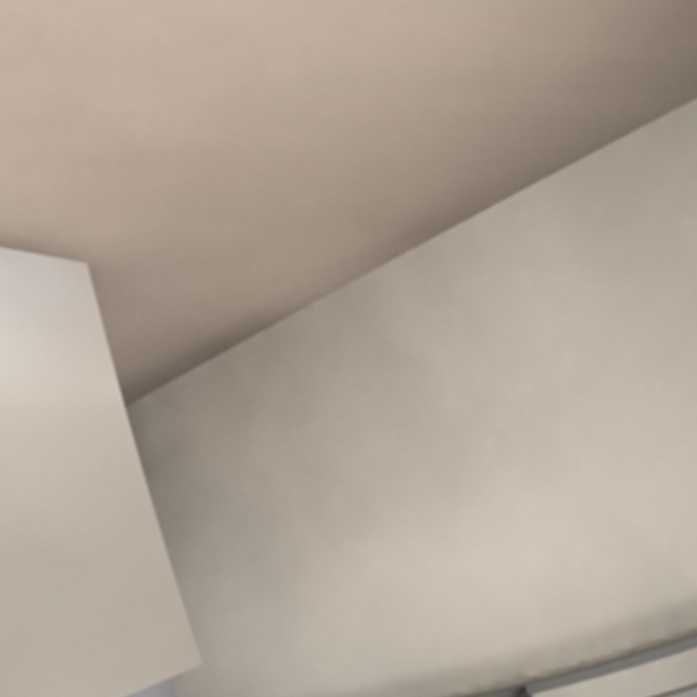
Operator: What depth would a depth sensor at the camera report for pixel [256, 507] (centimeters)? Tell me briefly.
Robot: Roughly 214 centimetres from the viewpoint.
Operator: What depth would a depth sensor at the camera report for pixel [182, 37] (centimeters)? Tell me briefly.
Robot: Roughly 87 centimetres from the viewpoint.
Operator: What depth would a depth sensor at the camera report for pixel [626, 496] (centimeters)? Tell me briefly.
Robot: Roughly 164 centimetres from the viewpoint.
